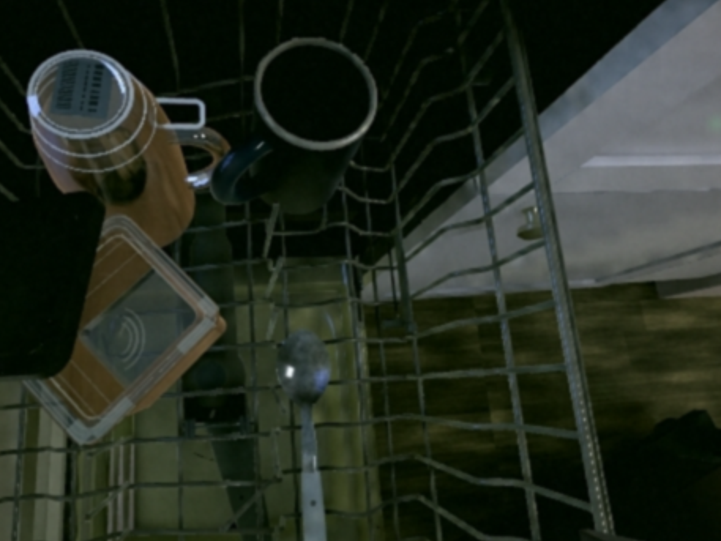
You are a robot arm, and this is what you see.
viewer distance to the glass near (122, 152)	23.0 centimeters
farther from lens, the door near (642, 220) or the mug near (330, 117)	the door
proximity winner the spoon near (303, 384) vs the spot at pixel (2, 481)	the spoon near (303, 384)
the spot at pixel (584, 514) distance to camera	88.7 centimeters
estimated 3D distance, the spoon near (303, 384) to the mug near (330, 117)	19.9 centimeters
